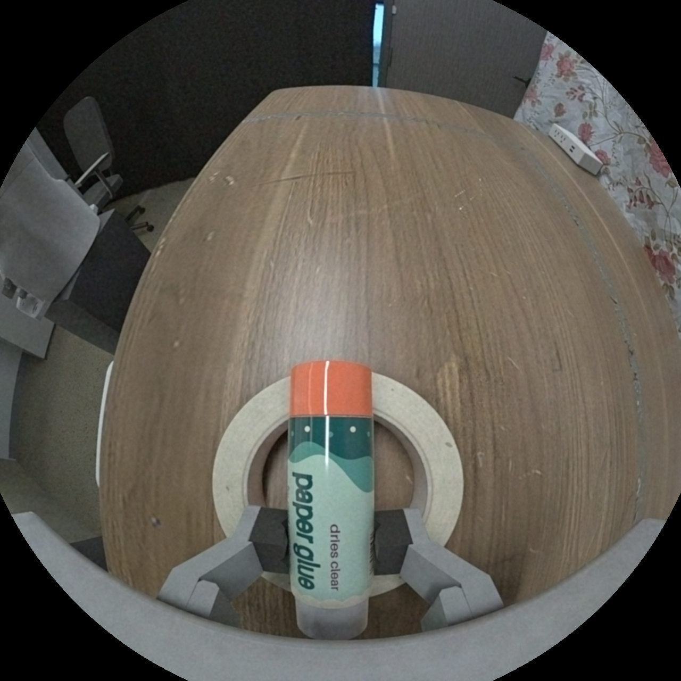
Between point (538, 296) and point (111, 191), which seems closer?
point (538, 296)

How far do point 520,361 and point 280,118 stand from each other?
16.28 inches

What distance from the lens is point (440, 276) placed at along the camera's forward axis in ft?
0.53

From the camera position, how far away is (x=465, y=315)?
15.1 centimetres

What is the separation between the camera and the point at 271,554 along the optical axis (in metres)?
0.05

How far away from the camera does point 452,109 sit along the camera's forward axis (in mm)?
308

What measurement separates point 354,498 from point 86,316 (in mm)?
361

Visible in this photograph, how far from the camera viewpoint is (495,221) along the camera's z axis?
18.5cm

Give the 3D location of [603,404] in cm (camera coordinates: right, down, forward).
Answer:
(21.1, 5.2, 12.4)

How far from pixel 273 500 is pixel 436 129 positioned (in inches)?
17.46

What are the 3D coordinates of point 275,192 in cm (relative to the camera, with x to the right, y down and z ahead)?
(-5.7, -12.9, 19.4)

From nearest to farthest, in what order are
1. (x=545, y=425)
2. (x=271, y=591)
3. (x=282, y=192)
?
1. (x=271, y=591)
2. (x=545, y=425)
3. (x=282, y=192)

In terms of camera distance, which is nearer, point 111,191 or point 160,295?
point 160,295

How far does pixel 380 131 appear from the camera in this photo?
0.802 feet

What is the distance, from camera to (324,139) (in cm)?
23.4

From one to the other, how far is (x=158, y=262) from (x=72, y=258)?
158mm

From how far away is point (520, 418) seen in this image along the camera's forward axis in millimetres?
126

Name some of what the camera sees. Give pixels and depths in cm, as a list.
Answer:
- glue stick (342,531): 5.5 cm
